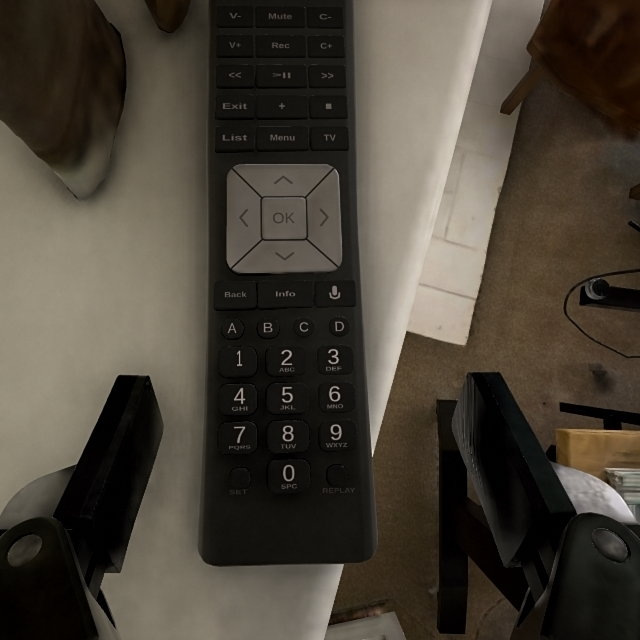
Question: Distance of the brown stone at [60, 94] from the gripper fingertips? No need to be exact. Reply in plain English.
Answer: 0.10 m, roughly.

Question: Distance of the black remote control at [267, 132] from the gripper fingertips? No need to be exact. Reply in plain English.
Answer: 0.07 m, roughly.

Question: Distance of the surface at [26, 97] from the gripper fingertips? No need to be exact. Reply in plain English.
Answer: 0.10 m, roughly.

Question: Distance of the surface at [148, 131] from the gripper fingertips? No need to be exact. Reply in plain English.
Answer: 0.11 m, roughly.

